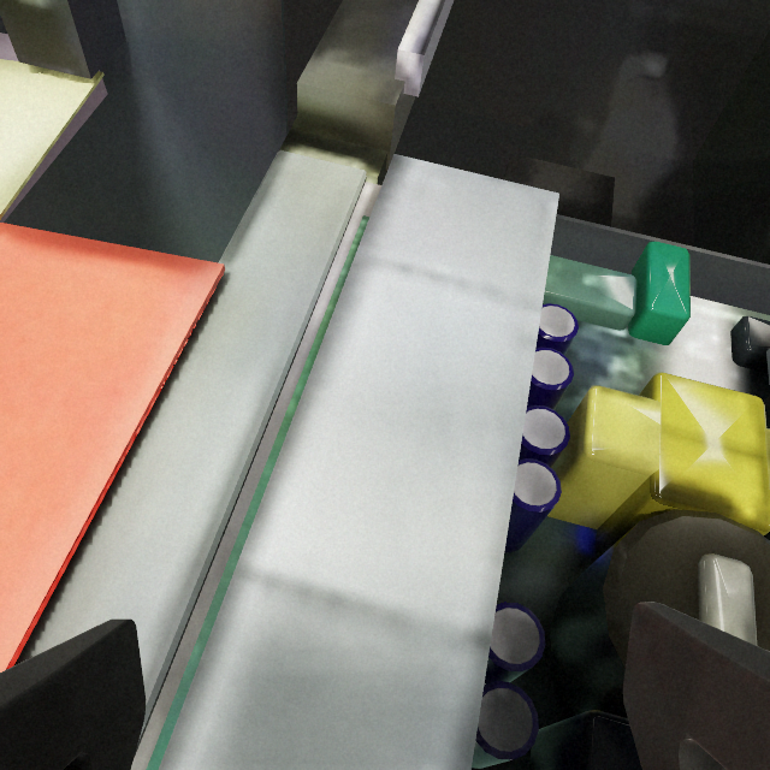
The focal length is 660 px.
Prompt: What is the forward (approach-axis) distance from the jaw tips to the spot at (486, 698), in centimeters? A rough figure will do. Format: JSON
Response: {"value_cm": 6}

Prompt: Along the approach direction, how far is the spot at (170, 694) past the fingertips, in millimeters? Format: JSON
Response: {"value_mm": 85}

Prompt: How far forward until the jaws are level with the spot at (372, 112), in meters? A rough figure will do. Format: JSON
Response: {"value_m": 0.26}

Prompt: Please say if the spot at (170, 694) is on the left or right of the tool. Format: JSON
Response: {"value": "left"}

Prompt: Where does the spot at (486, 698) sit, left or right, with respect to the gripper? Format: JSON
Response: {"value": "right"}

